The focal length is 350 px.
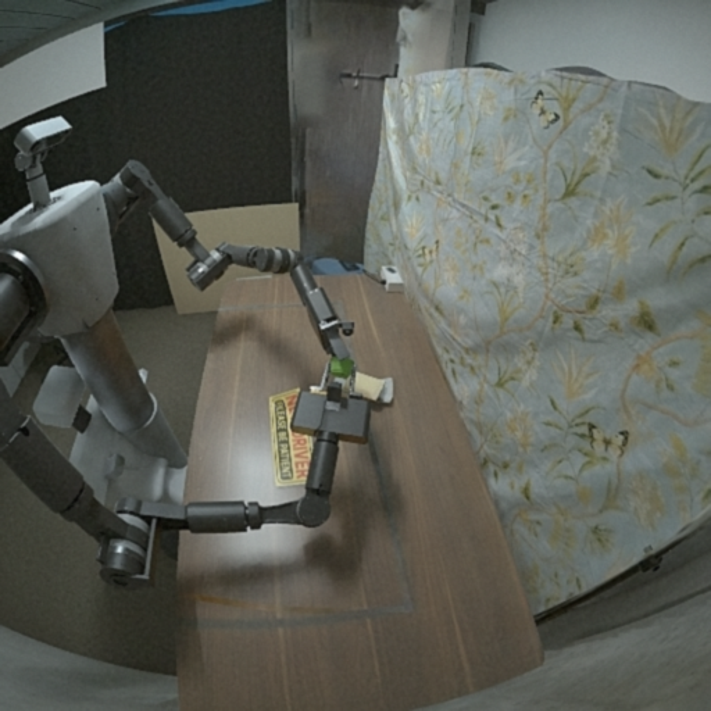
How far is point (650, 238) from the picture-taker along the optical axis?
336mm

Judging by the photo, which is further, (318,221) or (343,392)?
(318,221)

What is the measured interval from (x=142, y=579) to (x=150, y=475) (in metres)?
0.62

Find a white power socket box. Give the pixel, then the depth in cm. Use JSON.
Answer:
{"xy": [388, 274], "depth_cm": 140.7}

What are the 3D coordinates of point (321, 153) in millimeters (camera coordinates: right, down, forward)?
(-221, -1314, 2017)

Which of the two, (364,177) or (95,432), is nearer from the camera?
(95,432)

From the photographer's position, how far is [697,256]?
0.27 m

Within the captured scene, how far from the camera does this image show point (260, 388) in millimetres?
980

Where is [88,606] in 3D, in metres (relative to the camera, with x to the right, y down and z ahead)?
(-1.260, 1.182, 1.004)

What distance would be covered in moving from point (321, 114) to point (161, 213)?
149.3 cm

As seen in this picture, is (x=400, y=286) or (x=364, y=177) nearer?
(x=400, y=286)

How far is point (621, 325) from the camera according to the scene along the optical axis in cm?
41.6

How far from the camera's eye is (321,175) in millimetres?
2135

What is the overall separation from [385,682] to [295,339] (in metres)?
0.99

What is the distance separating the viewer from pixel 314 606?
56.5 centimetres

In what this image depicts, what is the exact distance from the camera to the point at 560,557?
0.53m

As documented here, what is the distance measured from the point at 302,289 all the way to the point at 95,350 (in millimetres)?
526

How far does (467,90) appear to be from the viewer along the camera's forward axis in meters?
0.65
